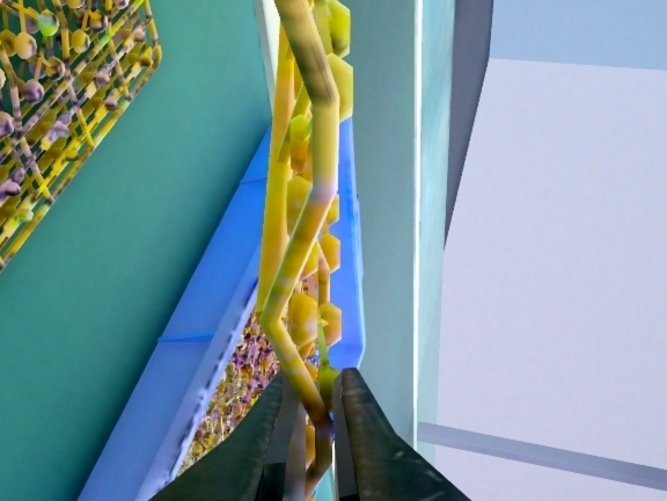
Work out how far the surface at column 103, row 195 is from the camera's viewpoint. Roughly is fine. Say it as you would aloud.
Thirty-seven centimetres
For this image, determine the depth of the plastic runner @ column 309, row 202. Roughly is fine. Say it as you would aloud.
Ten centimetres
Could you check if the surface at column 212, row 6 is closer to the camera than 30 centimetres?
No
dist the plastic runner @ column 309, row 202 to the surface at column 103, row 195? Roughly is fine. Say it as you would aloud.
Twenty-nine centimetres
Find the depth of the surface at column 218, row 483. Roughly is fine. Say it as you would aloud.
Nine centimetres
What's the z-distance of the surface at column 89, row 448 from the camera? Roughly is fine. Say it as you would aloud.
Thirty-nine centimetres
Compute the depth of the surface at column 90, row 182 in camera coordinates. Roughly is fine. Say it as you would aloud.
Thirty-five centimetres
